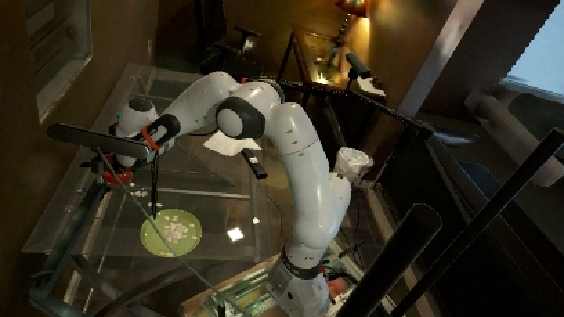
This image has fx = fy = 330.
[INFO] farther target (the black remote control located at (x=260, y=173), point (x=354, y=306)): The black remote control located at (x=260, y=173)
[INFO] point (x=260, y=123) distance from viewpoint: 0.77 m
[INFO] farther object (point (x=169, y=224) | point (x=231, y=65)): Point (x=231, y=65)
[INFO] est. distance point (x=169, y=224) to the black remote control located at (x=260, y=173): 0.43 m
